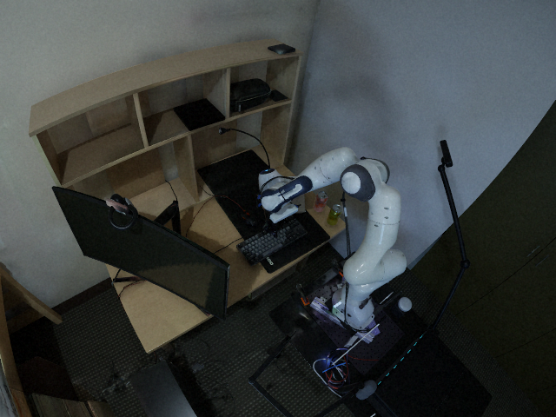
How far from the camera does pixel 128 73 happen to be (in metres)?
0.948

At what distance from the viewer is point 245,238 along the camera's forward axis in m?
1.429

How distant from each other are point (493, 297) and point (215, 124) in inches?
87.46

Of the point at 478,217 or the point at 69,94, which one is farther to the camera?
the point at 478,217

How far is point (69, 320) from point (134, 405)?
831 mm

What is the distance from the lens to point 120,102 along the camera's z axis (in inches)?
42.09

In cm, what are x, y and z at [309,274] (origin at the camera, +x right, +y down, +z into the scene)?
(25.2, 52.2, 221.0)

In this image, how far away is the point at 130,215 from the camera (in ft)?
2.586

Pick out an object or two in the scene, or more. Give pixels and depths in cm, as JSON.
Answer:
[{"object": "black case", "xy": [259, 94], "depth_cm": 127.4}, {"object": "flat black box", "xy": [190, 118], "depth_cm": 119.9}, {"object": "computer monitor", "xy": [187, 269], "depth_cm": 87.3}]

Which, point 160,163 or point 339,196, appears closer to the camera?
point 160,163

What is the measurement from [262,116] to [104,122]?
95.9 centimetres

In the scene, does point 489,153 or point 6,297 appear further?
point 6,297

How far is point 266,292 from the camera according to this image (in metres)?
2.069

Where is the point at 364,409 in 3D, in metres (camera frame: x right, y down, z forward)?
(0.369, 0.858, 0.961)

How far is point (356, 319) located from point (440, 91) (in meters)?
1.116

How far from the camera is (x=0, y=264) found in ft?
3.491

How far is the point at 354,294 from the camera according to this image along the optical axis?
1060 mm

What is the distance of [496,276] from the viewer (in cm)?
157.6
